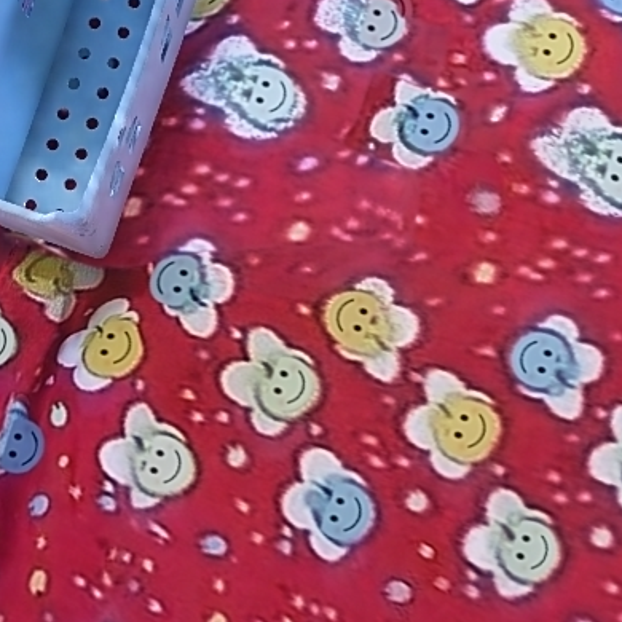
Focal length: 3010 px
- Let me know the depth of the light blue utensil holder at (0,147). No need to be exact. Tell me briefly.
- The depth is 1.2 m.
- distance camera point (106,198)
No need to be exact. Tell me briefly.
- The depth is 1.2 m.
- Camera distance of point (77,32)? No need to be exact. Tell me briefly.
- 1.3 m.
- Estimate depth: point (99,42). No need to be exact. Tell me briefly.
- Around 1.3 m.
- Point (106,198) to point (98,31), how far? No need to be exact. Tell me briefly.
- approx 0.1 m
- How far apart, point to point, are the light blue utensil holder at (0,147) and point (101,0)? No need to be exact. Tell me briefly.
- About 0.1 m apart.
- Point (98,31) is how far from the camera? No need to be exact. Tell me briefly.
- Depth: 1.3 m.
